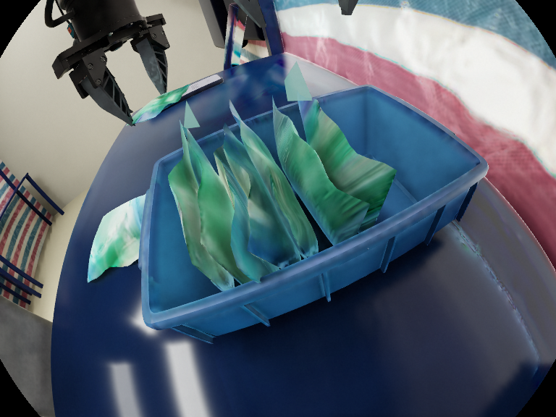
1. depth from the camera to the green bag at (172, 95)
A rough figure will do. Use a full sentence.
The range from the camera to the green bag at (172, 95) is 19 centimeters.
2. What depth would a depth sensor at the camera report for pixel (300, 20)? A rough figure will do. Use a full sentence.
The depth of pixel (300, 20) is 30 centimeters.
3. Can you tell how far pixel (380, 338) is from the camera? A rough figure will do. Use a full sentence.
Seen from the camera, pixel (380, 338) lies at a depth of 8 centimeters.
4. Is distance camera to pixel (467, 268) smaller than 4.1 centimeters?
No.
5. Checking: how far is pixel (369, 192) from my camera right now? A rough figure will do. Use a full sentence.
The range from the camera to pixel (369, 192) is 8 centimeters.
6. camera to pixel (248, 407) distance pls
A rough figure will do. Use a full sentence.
From the lens, pixel (248, 407) is about 7 centimeters away.
